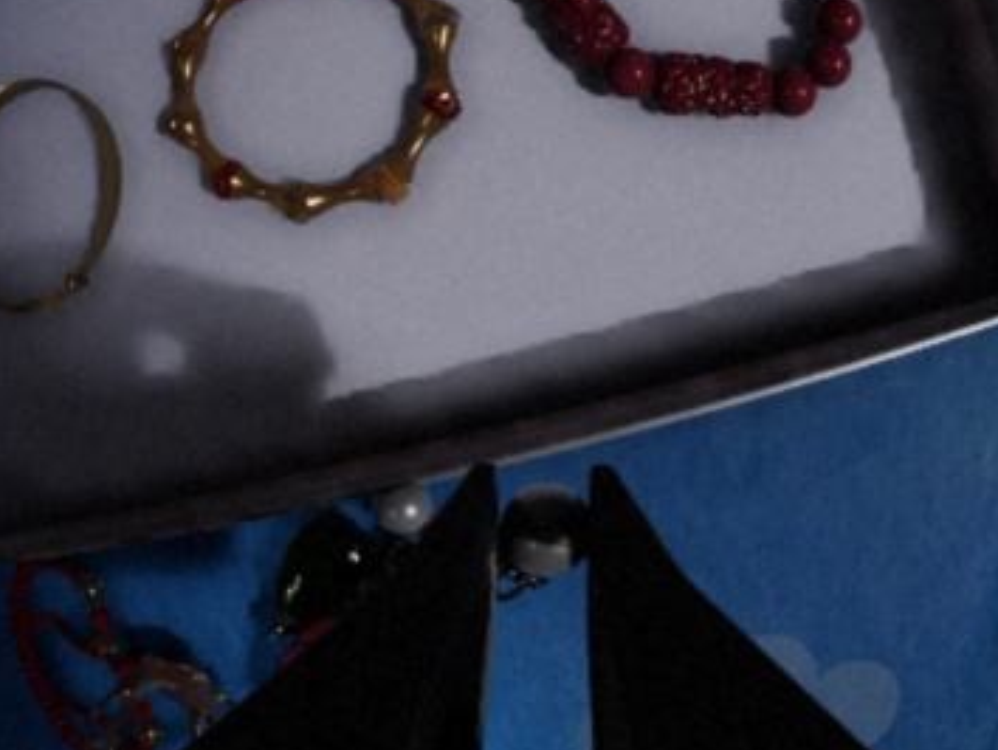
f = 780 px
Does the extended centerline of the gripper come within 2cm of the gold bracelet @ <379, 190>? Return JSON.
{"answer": false}
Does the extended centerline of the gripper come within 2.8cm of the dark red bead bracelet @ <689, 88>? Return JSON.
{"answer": false}
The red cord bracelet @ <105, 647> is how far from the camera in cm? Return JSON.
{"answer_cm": 17.6}
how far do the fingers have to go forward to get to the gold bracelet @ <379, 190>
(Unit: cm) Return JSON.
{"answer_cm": 7.3}
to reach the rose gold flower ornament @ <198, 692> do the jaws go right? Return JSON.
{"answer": false}
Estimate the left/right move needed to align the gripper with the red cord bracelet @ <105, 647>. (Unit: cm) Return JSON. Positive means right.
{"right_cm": -11.2}
